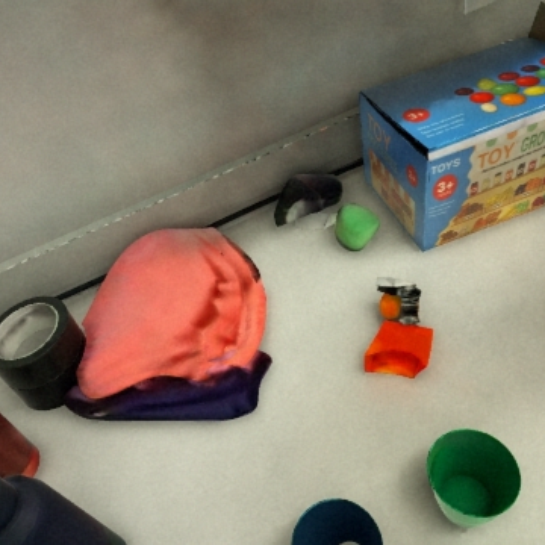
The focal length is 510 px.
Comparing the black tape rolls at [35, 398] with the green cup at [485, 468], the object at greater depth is the black tape rolls.
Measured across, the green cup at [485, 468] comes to 8.2 centimetres.
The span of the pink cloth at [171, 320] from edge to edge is 26.2 centimetres.
